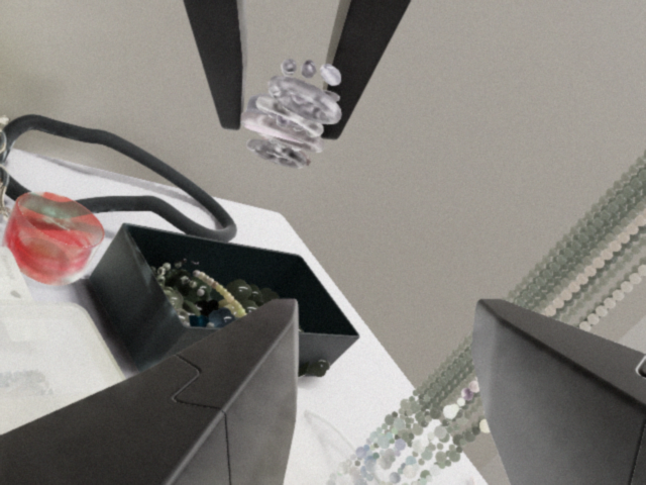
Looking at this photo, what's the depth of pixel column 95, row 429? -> 6 cm
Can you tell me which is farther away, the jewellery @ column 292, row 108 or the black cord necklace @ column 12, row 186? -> The black cord necklace
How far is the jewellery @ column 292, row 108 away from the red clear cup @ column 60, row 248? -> 25 cm
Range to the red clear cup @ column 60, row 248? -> 35 cm
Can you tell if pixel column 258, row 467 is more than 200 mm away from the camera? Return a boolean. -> False
